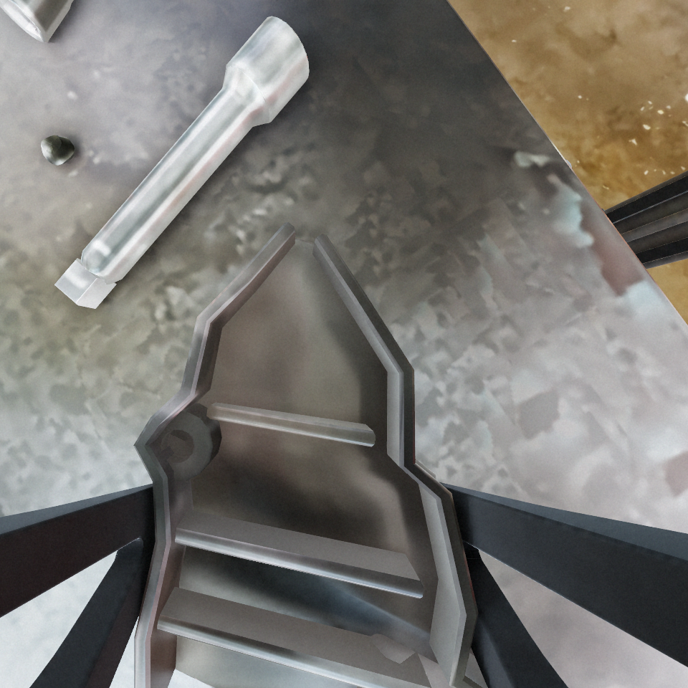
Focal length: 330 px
fingertip offset to the silver extension bar near (263, 95) (m; positive means left and down and forward)	0.013, -0.133, 0.049
